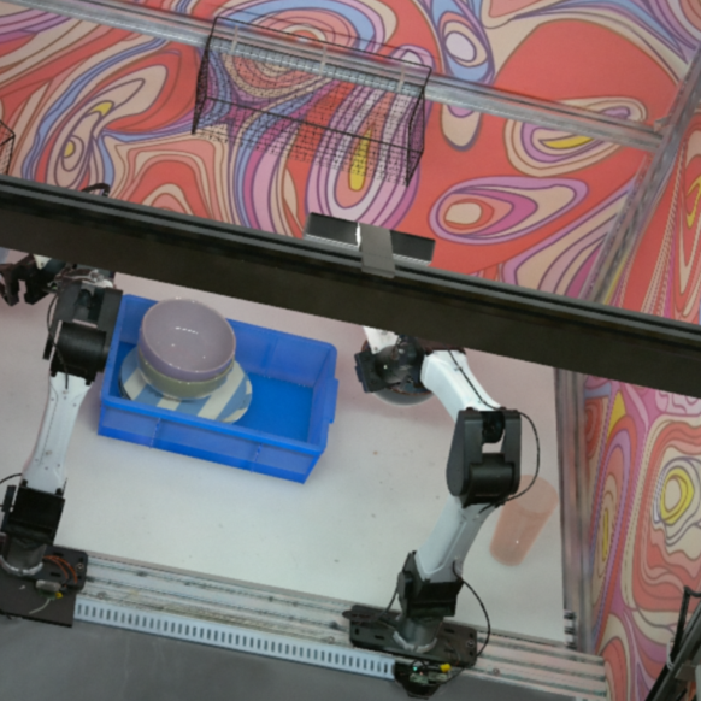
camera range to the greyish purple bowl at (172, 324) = 4.53 m.
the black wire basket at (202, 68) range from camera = 4.50 m.
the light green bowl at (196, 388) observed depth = 4.44 m.
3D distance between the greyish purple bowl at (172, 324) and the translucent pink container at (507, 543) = 0.63 m.
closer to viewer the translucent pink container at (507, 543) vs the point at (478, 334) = The point at (478, 334).
